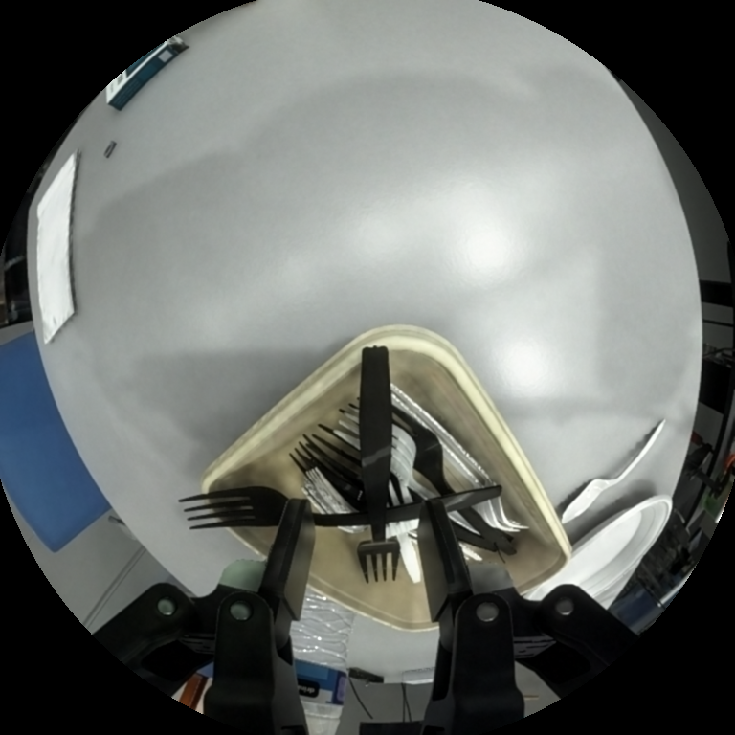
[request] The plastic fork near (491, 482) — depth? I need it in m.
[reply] 0.140 m
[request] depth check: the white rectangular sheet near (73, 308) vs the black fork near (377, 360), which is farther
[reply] The white rectangular sheet
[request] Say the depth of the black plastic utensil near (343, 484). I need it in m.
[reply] 0.128 m
